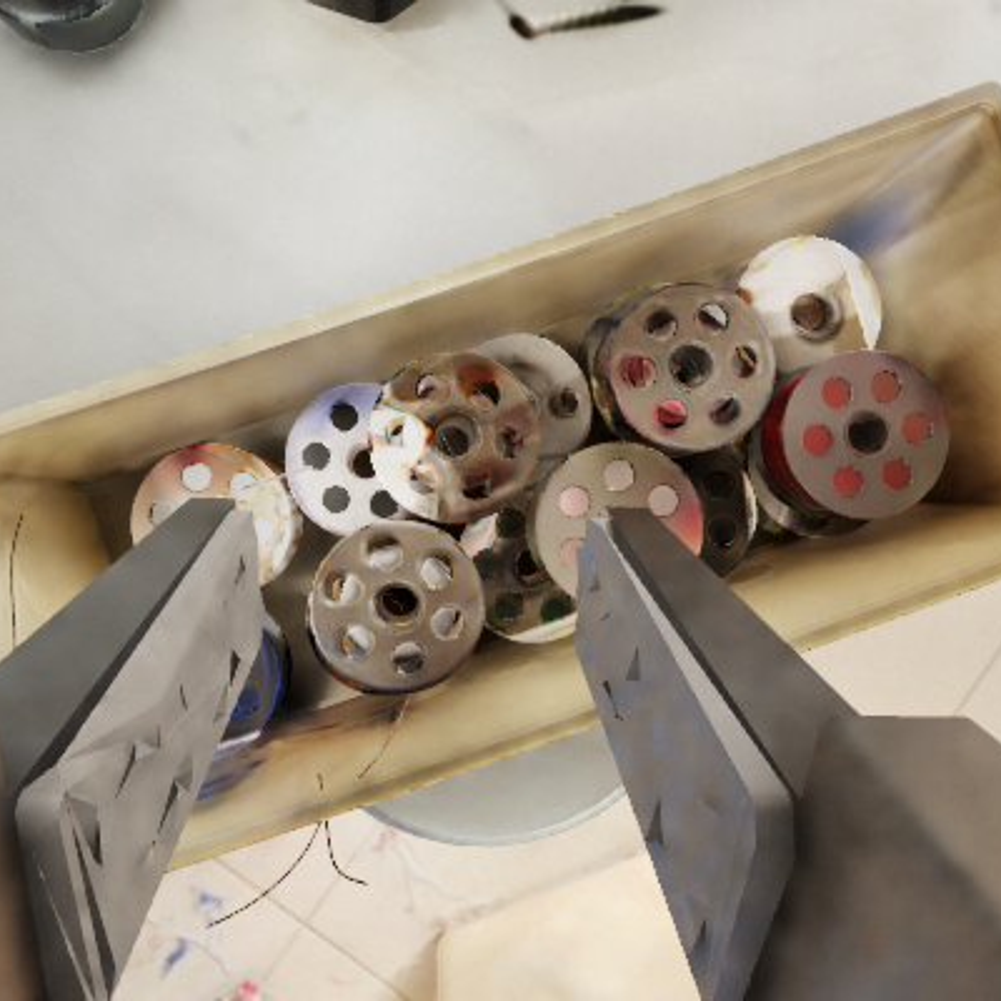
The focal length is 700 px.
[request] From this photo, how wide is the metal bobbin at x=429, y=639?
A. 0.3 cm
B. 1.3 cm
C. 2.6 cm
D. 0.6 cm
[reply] C. 2.6 cm
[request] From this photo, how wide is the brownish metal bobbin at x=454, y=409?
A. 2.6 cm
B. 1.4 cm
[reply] A. 2.6 cm
